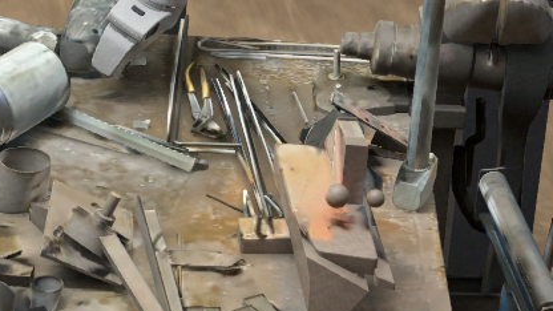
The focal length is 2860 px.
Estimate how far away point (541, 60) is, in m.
4.137
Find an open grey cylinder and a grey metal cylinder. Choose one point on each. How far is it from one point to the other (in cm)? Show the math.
Open grey cylinder: at (21, 168), depth ≈ 391.3 cm
Grey metal cylinder: at (16, 77), depth ≈ 401.4 cm
Offset across the image ≈ 12.2 cm
Depth offset = 401.4 − 391.3 = 10.1 cm
Total distance = √(offset across the image² + depth offset²) = √(12.2² + 10.1²) = 15.8 cm
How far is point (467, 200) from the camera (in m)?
4.276
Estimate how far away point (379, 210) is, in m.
3.918
